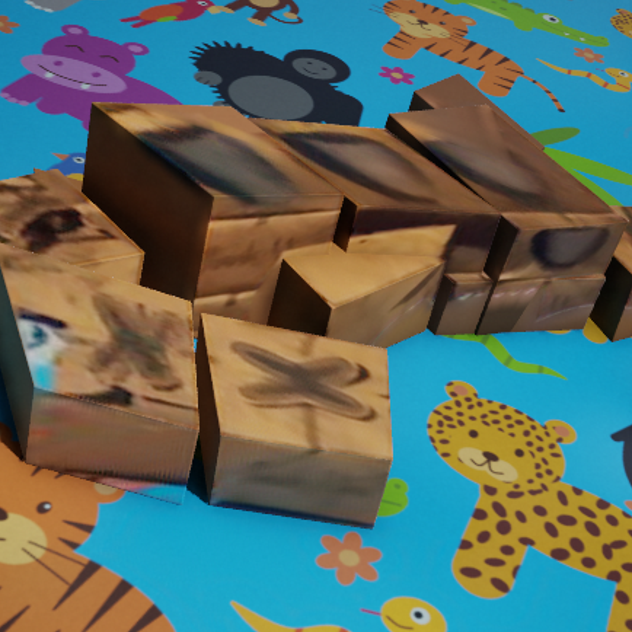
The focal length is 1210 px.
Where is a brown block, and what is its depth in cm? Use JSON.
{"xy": [80, 389], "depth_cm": 57.1}
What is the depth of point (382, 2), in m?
1.178
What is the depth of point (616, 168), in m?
1.007
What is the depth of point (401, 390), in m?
0.707
